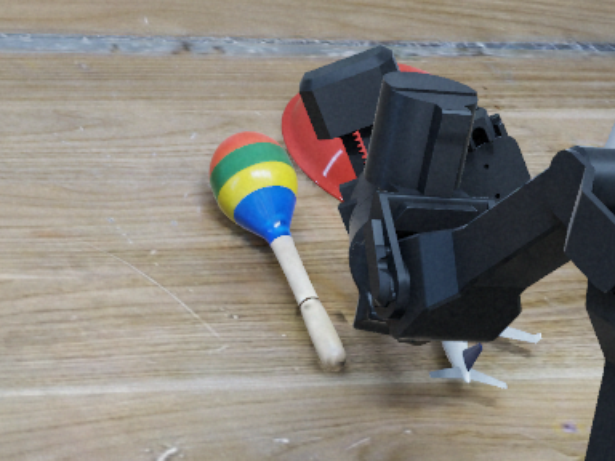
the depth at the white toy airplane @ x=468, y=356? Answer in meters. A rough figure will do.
1.9 m
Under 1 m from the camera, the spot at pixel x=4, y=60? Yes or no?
no
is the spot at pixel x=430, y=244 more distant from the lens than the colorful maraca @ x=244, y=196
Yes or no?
no
